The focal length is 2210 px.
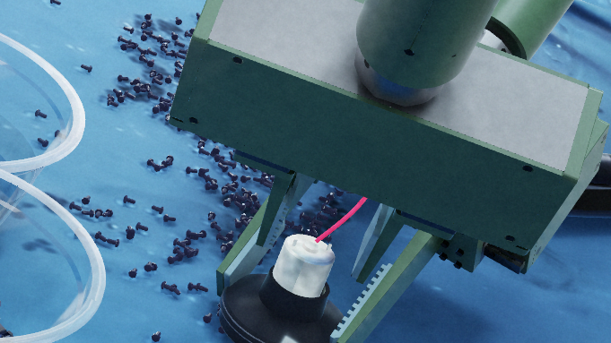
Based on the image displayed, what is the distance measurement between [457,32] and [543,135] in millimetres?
79

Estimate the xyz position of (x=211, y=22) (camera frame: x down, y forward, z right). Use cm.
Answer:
(-5.6, 82.6, -3.5)

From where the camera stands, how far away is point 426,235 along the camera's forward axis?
100.9cm

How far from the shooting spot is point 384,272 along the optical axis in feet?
3.28

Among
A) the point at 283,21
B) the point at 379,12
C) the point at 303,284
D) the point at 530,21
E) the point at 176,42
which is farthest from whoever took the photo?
the point at 176,42

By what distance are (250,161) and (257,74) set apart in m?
0.07

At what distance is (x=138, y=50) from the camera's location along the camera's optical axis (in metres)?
1.22

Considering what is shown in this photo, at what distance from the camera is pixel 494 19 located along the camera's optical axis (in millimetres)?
1062

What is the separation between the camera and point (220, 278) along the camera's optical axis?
3.289ft

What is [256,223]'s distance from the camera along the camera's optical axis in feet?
3.32

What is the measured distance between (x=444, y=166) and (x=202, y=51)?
0.10 meters

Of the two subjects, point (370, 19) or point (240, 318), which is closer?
point (370, 19)

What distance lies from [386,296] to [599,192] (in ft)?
0.78

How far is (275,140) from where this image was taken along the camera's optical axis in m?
0.87

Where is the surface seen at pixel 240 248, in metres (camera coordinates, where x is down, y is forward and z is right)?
(0.035, 1.004, -0.029)

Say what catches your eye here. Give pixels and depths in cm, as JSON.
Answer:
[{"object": "scattered black screws", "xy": [189, 234], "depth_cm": 105.7}, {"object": "motor", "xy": [307, 253], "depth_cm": 98.4}, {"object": "black housing", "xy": [247, 311], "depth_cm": 98.8}]

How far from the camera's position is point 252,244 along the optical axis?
1.01 metres

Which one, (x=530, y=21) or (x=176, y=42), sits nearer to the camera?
(x=530, y=21)
